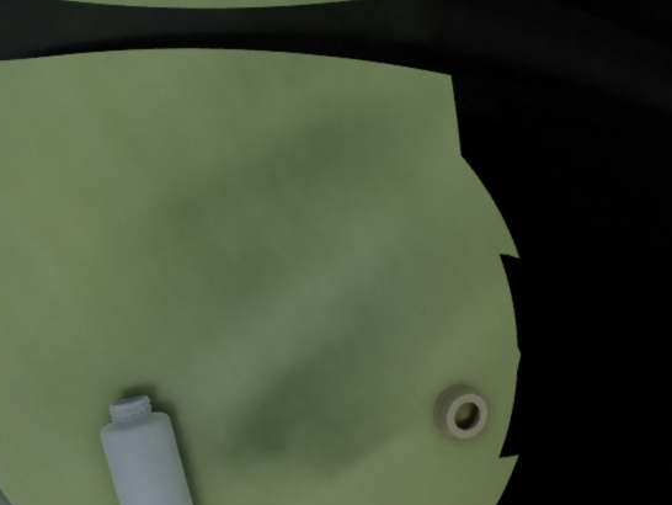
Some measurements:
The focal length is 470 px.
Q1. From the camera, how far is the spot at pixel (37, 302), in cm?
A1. 25.2cm

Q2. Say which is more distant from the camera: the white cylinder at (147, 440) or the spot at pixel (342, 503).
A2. the spot at pixel (342, 503)

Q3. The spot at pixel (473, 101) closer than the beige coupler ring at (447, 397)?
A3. yes

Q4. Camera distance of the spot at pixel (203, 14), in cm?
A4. 1.5cm

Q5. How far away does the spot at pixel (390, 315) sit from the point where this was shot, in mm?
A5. 289mm

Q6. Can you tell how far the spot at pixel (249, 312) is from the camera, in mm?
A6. 275mm

